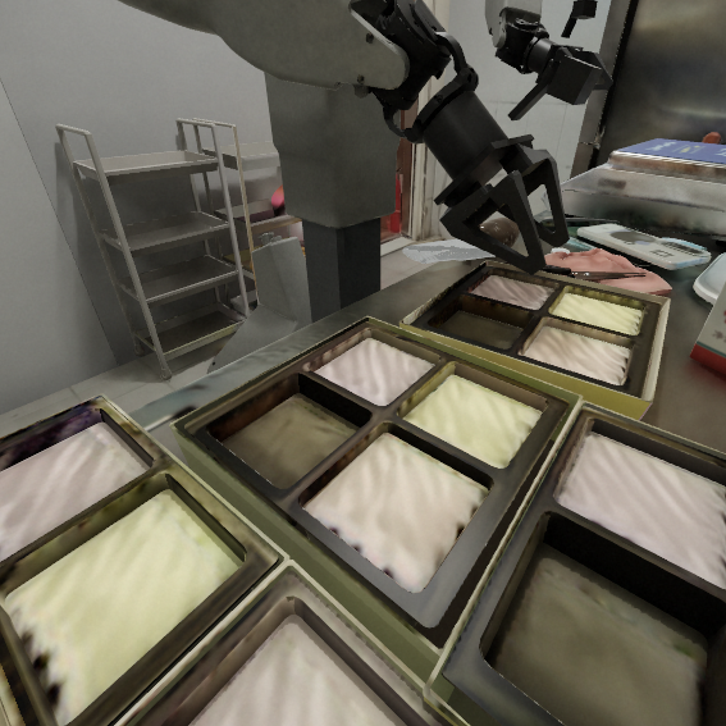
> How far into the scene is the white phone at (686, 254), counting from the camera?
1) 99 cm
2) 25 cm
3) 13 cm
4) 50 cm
4
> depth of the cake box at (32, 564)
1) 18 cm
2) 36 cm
1
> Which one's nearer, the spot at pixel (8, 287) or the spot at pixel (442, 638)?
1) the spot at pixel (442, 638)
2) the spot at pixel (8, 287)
1
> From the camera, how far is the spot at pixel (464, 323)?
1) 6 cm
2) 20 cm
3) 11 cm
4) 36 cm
4
